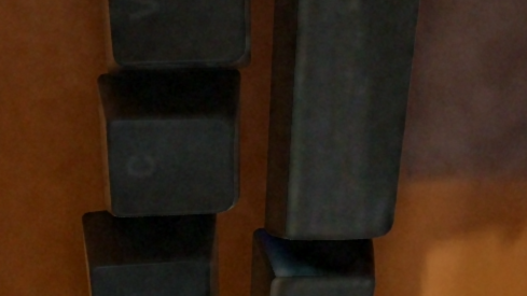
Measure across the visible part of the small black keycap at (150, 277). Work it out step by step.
Actual size: about 1.8 cm
Endpoints: (87, 280), (218, 274)
Size in the image = sqrt((218 - 87)^2 + (280 - 274)^2) = 131 px
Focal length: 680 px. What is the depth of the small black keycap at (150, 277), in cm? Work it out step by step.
Distance = focal length * actual size / size in the image = 680 * 1.8 / 131 = 9.3 cm
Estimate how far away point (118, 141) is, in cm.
7.8
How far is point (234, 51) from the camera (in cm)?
7.6
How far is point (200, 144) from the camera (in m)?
0.08
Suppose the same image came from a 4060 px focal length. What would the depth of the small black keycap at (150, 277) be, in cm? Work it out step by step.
Distance = focal length * actual size / size in the image = 4060 * 1.8 / 131 = 55.8 cm
